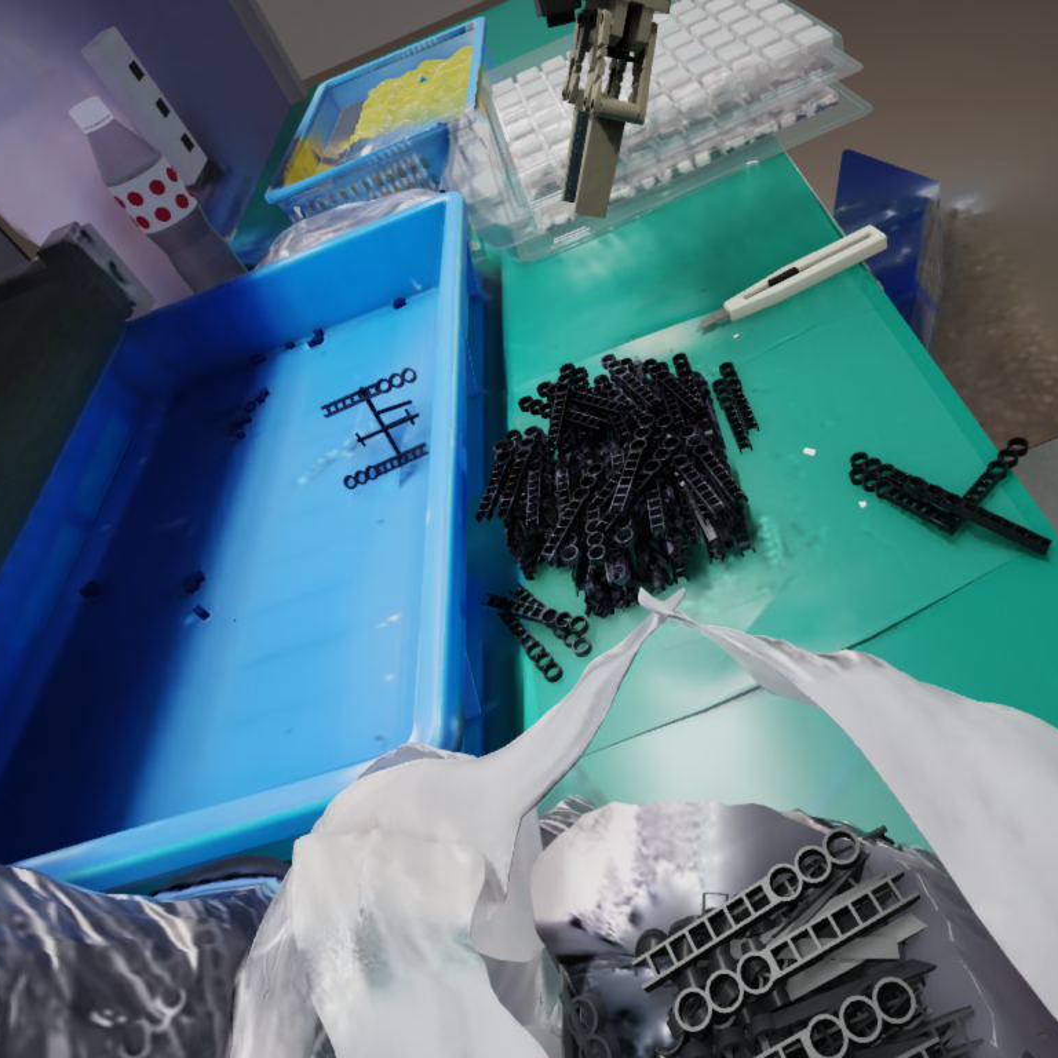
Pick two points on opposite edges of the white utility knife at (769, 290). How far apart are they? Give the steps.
Real size ≈ 14.2 cm
Opposite edges: (698, 326), (884, 233)
Size in pixels = √((884 - 698)² + (326 - 233)²) = 208 px
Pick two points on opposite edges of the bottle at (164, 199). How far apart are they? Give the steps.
Real size ≈ 6.2 cm
Opposite edges: (134, 223), (185, 185)
Size in pixels = √((185 - 134)² + (223 - 185)²) = 64 px
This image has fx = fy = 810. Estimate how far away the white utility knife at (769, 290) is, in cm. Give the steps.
Distance = focal length × real size / size in pixels = 810 × 14.2 / 208 = 55.3 cm
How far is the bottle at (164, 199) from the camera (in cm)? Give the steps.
Distance = focal length × real size / size in pixels = 810 × 6.2 / 64 = 78.5 cm
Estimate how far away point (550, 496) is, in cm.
46.0
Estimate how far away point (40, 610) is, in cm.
58.7
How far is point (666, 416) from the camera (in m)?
0.44
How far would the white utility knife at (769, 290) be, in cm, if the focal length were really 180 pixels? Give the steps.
Distance = focal length × real size / size in pixels = 180 × 14.2 / 208 = 12.3 cm
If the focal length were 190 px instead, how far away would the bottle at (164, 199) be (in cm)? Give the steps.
Distance = focal length × real size / size in pixels = 190 × 6.2 / 64 = 18.4 cm
